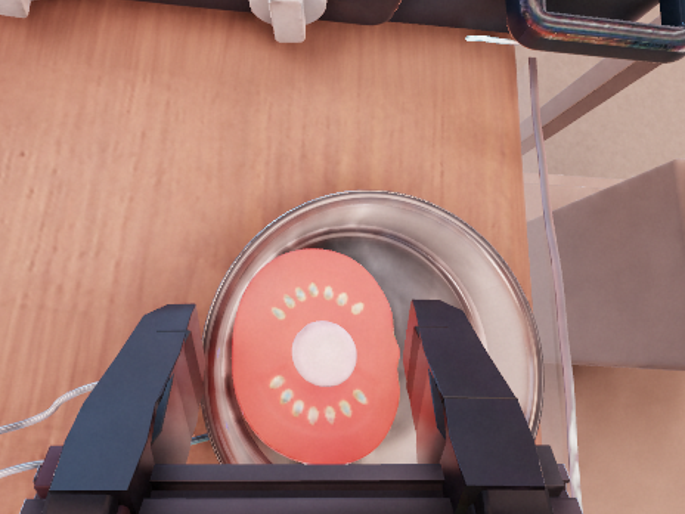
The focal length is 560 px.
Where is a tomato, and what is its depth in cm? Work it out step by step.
Position in the image: (341, 378)
Opposite edges: (232, 355), (400, 355)
Size in pixels = 400 − 232 = 168 px
Real size ≈ 4.7 cm
Depth = focal length × real size / size in pixels = 560 × 4.7 / 168 = 15.7 cm
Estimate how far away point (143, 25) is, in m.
0.206
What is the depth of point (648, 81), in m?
1.096
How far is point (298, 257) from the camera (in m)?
0.167
